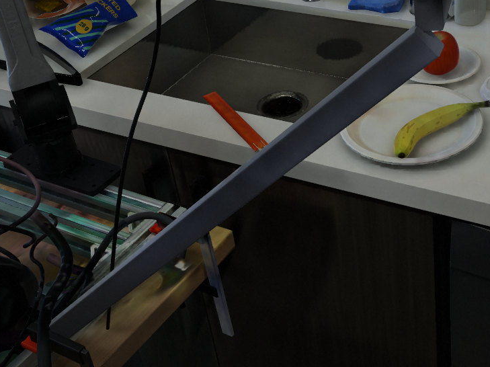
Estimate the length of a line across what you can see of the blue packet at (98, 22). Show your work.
Physical size ≈ 16.2 cm
Endpoints: (61, 42), (130, 6)
Size in the image = sqrt((130 - 61)^2 + (42 - 6)^2) = 78 px
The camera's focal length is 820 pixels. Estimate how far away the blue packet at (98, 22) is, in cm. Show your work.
Depth = focal length * physical size / size in the image = 820 * 16.2 / 78 = 170.3 cm
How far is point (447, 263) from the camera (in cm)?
133.6
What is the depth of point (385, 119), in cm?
134.2
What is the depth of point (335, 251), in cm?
136.7
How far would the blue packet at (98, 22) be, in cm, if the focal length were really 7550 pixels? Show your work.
Depth = focal length * physical size / size in the image = 7550 * 16.2 / 78 = 1568.1 cm
